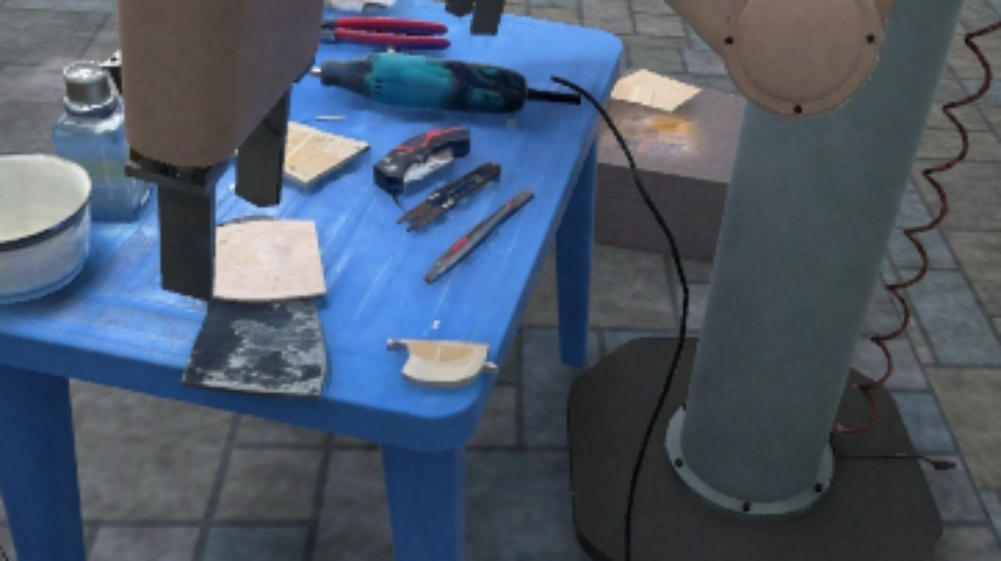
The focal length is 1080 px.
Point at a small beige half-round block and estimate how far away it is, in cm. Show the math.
Pixel: (449, 360)
Edge pixels: (406, 363), (492, 363)
Span in the image = 492 - 406 = 86 px
Actual span ≈ 6.0 cm
Distance = focal length · actual span / span in the image = 1080 · 6.0 / 86 = 75.3 cm
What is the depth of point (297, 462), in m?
1.32
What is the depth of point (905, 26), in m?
0.92
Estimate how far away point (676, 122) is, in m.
1.78
